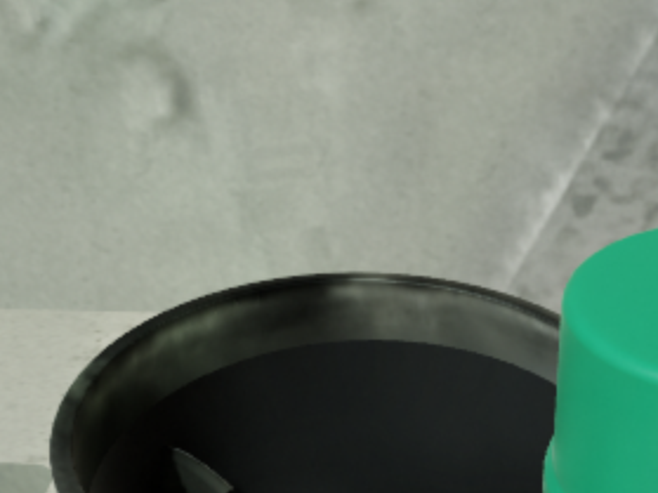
Input: Find the distance between the surface at (362, 291) and the camera. Reply in plain English.
Output: 32.6 centimeters.
Input: Please compare the surface at (456, 112) and the surface at (145, 437) and say which is nearer to the camera. Reply in plain English.
Output: Looks like the surface at (145, 437).
Input: What's the distance to the surface at (626, 465) from the camera position? Reply in plain English.
Output: About 15.8 centimeters from the camera.
Input: what depth is the surface at (635, 196) at
Reply in plain English.
Output: It's 62.1 centimeters away.
Input: Find the depth of the surface at (281, 55). Reply in plain English.
Output: The depth is 61.3 centimeters.
Input: How far is it from the surface at (112, 24) over to the surface at (362, 291)? Reply in plain English.
Output: They're about 31.7 centimeters apart.
